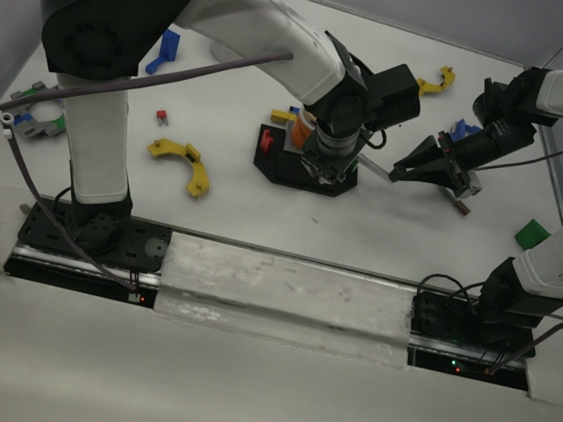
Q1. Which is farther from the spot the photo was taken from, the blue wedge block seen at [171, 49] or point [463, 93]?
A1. point [463, 93]

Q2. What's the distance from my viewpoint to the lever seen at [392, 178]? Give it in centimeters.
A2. 69.4 cm

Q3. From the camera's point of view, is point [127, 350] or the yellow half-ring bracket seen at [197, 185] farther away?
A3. the yellow half-ring bracket seen at [197, 185]

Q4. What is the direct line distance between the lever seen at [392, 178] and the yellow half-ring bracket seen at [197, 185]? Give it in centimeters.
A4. 33.3 cm

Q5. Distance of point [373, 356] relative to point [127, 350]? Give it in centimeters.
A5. 35.8 cm

